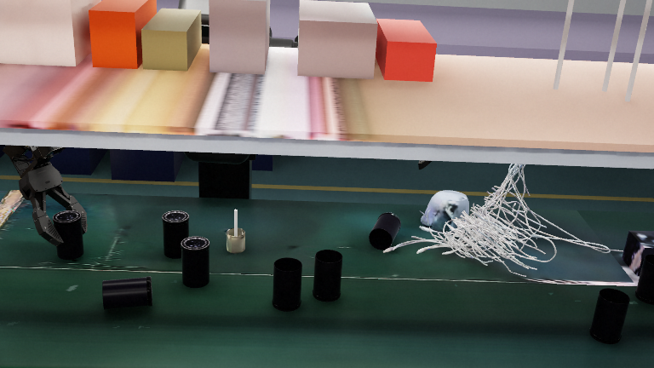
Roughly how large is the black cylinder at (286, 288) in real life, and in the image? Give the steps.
True size ~ 11.6 cm
Edges: (286, 311), (287, 257)
Apparent size = sqrt((287 - 286)**2 + (311 - 257)**2) = 54 px
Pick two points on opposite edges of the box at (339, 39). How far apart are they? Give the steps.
True size ~ 14.1 cm
Edges: (298, 37), (376, 41)
Apparent size = sqrt((376 - 298)**2 + (41 - 37)**2) = 78 px
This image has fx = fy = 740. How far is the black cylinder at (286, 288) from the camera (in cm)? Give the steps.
Distance = focal length * true size / apparent size = 740 * 11.6 / 54 = 159.0 cm
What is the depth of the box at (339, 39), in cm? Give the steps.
Distance = focal length * true size / apparent size = 740 * 14.1 / 78 = 133.8 cm
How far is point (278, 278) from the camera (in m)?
1.56
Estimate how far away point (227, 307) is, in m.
1.59
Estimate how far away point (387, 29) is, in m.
1.43
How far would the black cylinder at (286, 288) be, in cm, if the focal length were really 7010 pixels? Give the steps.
Distance = focal length * true size / apparent size = 7010 * 11.6 / 54 = 1505.9 cm
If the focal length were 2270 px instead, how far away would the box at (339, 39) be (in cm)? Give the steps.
Distance = focal length * true size / apparent size = 2270 * 14.1 / 78 = 410.3 cm
